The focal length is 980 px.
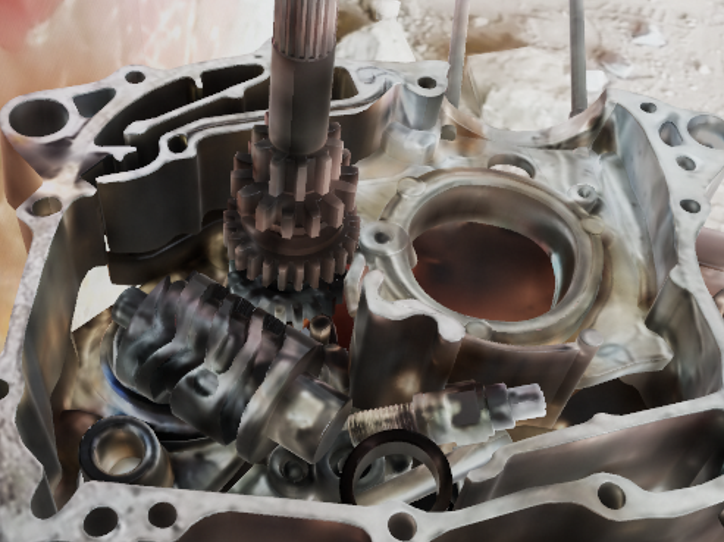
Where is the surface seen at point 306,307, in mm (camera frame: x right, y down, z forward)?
(-19, 12, 327)

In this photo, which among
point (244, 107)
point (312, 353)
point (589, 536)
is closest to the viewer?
point (589, 536)

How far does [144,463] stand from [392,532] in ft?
0.24

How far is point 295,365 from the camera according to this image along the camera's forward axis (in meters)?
0.27

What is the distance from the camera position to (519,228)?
358 mm

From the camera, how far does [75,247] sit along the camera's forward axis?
0.994ft

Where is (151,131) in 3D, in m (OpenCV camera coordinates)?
(-0.069, -0.046, 0.318)

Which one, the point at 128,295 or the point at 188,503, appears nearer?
the point at 188,503

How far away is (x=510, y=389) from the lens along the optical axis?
11.22 inches

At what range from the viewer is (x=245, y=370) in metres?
0.27

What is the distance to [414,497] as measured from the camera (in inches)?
11.18

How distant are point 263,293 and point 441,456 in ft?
0.30

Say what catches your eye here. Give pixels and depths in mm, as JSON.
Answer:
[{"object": "metal shift drum", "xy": [222, 378], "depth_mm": 270}, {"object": "spark plug", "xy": [444, 410], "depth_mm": 283}, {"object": "dark sleeve", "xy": [417, 447], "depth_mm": 269}, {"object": "gear shaft", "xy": [276, 176], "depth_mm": 281}]

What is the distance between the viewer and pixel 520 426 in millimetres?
315

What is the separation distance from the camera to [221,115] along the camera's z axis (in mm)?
335

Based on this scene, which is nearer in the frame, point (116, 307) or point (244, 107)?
point (116, 307)

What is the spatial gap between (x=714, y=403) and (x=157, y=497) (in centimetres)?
15.1

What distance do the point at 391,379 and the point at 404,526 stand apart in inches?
2.54
